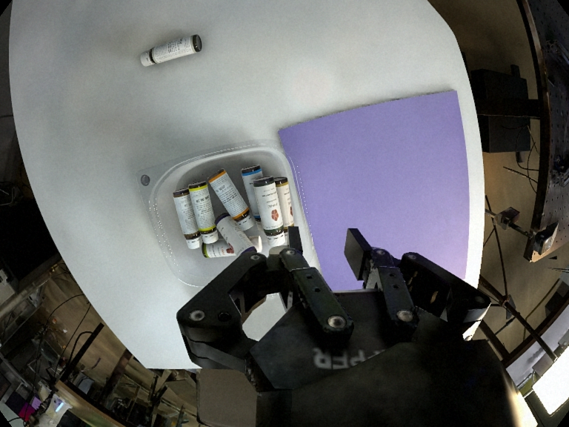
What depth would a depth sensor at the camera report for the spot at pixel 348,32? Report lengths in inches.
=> 8.9 inches.
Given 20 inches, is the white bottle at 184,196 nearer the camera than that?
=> Yep.
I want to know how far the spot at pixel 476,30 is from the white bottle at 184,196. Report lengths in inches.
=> 63.2 inches.
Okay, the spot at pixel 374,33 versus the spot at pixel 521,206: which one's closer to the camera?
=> The spot at pixel 374,33.
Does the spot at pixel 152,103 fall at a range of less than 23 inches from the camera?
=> Yep.
